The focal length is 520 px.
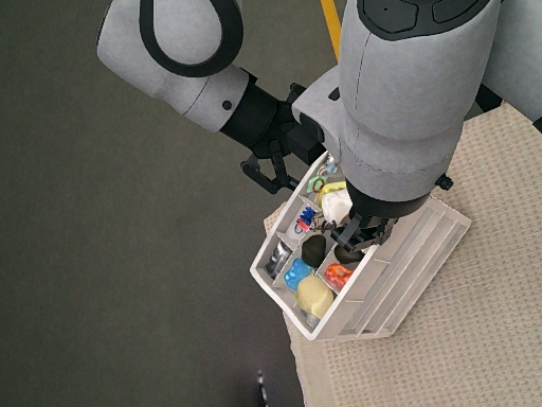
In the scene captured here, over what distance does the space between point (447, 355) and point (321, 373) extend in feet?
0.689

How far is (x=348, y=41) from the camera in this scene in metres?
0.290

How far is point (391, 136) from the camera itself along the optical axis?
1.056ft

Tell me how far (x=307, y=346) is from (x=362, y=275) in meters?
0.331

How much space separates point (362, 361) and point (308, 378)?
0.340 feet

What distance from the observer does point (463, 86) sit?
28.7 cm

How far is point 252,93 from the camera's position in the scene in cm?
64.3

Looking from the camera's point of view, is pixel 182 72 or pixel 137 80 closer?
pixel 182 72

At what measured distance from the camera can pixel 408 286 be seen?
0.724 meters

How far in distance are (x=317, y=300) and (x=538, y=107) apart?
1.203 feet

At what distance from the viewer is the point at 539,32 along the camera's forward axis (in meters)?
0.294

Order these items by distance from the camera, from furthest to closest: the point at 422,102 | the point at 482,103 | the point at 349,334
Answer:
1. the point at 482,103
2. the point at 349,334
3. the point at 422,102

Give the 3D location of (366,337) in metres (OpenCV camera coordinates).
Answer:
(0.133, 0.186, 0.724)

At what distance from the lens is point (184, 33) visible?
1.590ft

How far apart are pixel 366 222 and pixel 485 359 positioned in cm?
38.8

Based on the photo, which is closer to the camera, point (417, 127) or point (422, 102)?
point (422, 102)

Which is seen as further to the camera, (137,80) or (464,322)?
(464,322)

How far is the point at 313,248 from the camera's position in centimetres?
63.2

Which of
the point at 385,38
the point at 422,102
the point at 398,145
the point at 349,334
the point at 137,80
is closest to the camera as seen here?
the point at 385,38

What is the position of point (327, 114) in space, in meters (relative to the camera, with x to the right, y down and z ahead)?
(0.044, -0.069, 0.403)

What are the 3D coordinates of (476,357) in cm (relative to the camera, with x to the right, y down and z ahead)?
(28.7, 21.5, 72.5)

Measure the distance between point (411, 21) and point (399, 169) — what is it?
0.119 metres

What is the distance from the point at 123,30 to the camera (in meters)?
0.575
